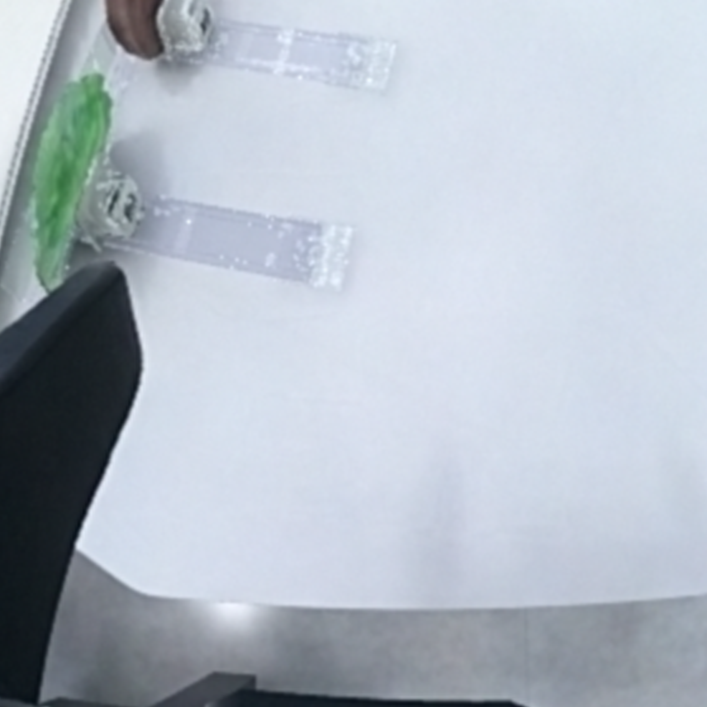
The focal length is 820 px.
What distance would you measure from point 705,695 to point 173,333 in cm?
99.0

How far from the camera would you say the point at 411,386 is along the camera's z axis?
0.42 metres

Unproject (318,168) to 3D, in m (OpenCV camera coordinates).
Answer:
(-0.021, -0.103, 0.450)

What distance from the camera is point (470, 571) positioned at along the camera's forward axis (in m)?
0.39

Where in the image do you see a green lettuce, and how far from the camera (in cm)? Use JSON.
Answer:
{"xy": [89, 127], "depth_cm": 39.1}

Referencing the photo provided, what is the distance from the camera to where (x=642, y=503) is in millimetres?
395

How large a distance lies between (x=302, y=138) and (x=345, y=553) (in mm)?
230

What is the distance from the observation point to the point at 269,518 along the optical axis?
40.4 cm

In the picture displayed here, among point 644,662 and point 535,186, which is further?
point 644,662

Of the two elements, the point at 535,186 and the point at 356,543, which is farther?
the point at 535,186

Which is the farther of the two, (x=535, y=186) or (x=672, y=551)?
(x=535, y=186)

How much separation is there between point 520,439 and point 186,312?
0.611 feet

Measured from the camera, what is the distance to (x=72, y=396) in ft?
0.40

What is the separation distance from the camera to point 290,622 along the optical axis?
3.629 ft

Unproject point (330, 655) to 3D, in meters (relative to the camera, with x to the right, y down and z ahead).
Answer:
(-0.040, 0.420, 1.092)

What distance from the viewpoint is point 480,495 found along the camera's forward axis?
0.40 metres

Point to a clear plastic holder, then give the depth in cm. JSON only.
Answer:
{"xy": [295, 236], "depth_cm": 43.6}

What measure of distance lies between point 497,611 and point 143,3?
0.93m

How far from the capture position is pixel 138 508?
408mm
